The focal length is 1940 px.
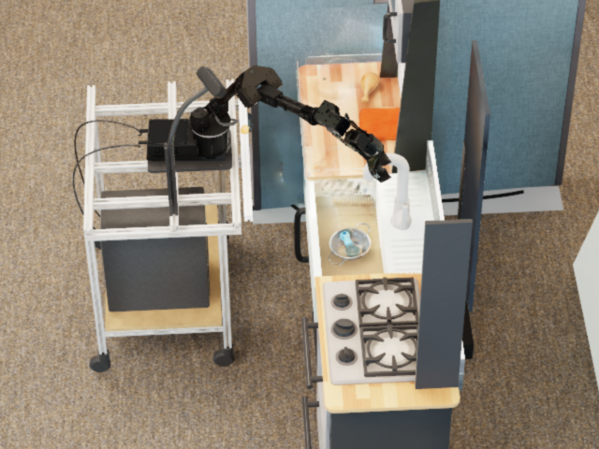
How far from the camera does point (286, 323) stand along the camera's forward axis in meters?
4.997

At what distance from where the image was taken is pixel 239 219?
4.517 meters

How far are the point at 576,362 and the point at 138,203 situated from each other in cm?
119.3

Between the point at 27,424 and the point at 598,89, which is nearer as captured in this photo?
the point at 27,424

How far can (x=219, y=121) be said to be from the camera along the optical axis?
4.560 meters

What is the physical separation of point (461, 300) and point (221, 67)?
1.889m

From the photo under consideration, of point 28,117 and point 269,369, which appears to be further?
point 28,117

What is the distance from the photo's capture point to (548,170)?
5.286m

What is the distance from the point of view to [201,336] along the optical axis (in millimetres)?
4968

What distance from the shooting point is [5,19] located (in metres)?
5.818

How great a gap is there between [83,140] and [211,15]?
63.5 centimetres

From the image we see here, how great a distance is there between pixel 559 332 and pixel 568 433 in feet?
1.055

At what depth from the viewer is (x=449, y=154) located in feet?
17.055

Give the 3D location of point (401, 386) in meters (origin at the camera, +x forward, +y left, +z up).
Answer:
(4.178, -0.218, -0.349)

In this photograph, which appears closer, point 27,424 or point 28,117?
point 27,424

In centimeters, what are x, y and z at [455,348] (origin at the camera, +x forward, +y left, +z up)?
(407.9, -32.7, -26.0)

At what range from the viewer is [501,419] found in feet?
15.689
